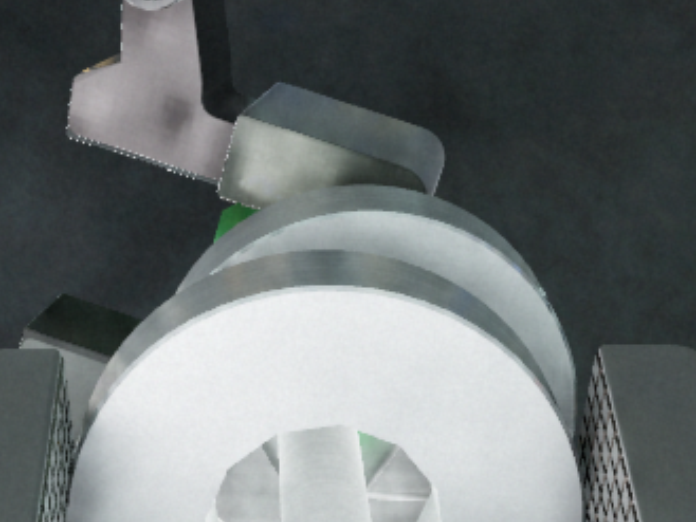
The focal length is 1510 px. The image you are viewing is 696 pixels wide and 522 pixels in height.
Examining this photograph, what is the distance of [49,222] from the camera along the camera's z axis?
0.231 m

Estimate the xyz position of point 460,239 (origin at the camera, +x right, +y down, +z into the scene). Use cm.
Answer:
(0.9, -0.2, 12.2)

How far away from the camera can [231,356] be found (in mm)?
99

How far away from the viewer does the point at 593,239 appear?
0.199m

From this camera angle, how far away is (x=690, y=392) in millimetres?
99

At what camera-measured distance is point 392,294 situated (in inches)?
3.86

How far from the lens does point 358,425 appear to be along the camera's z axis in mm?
101

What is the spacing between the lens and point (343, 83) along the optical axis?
0.208 meters

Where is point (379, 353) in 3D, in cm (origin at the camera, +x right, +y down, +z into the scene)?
(0.2, 0.6, 9.9)

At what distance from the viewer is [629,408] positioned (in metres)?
0.098

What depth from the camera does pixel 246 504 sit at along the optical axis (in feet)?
0.382
